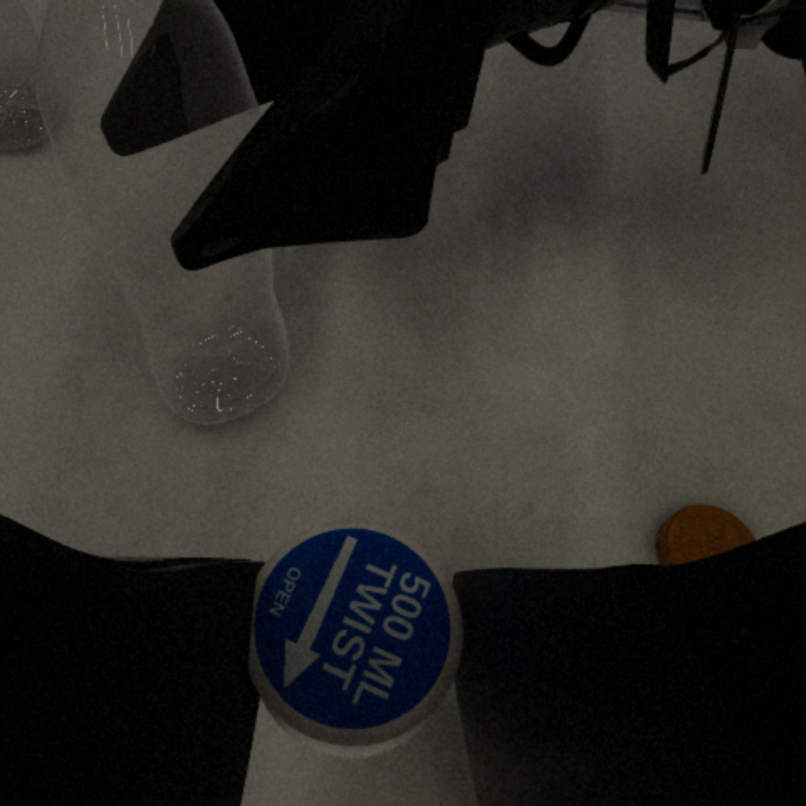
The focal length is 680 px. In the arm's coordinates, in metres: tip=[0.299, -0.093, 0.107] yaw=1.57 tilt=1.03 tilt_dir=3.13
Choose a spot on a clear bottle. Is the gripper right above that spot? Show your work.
Clear bottle: pixel (163, 153)
Spot straight below the gripper: (340, 707)
Gap right in the picture ≈ -0.048 m
Gap up in the picture ≈ 0.116 m
Picture right, in the arm's axes = (cos(yaw), sin(yaw)) = (cos(1.57), sin(1.57)) = (0.001, 1.000)
Picture up, in the arm's axes = (-sin(yaw), cos(yaw)) = (-1.000, 0.001)
Move = gap right × picture right + gap up × picture up = -0.048 × (0.001, 1.000) + 0.116 × (-1.000, 0.001) = (-0.116, -0.048) m
Target = tip + move = (0.299, -0.093) + (-0.116, -0.048) = (0.183, -0.141) m
Distance to move = √((-0.116)² + (-0.048)²) = 0.126 m
Lined up (within 0.02 m)? 0.126 ≥ 0.02, so no
